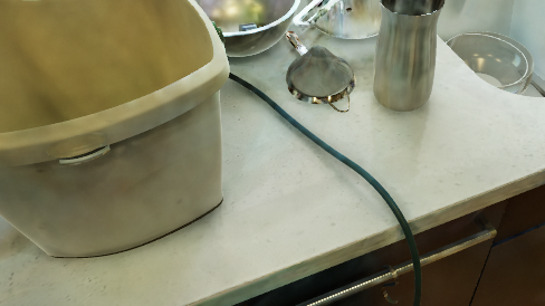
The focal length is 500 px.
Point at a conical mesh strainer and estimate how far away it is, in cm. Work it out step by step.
Location: (308, 82)
Edge pixels: (290, 64), (356, 83)
Size in pixels = sqrt((356 - 290)^2 + (83 - 64)^2) = 69 px
Real size: about 10.1 cm
Distance from the camera = focal length * real size / size in pixels = 500 * 10.1 / 69 = 73.2 cm
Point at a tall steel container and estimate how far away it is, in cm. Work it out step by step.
Location: (417, 31)
Edge pixels: (376, 44), (436, 49)
Size in pixels = sqrt((436 - 376)^2 + (49 - 44)^2) = 60 px
Real size: about 7.8 cm
Distance from the camera = focal length * real size / size in pixels = 500 * 7.8 / 60 = 65.0 cm
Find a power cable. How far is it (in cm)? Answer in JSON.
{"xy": [296, 123], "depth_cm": 67.1}
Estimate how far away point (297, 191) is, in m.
0.604
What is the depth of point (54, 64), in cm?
54.6
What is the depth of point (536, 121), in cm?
68.5
